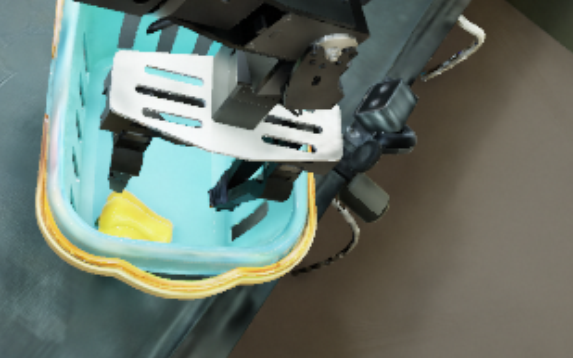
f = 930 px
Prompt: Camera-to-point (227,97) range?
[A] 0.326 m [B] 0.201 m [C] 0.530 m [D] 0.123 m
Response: [C] 0.530 m

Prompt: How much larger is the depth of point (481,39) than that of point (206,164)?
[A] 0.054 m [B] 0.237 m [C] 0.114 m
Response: [B] 0.237 m

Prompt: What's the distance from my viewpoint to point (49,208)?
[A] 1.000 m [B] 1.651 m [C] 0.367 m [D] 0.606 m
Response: [D] 0.606 m

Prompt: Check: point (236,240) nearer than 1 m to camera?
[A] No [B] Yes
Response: [B] Yes

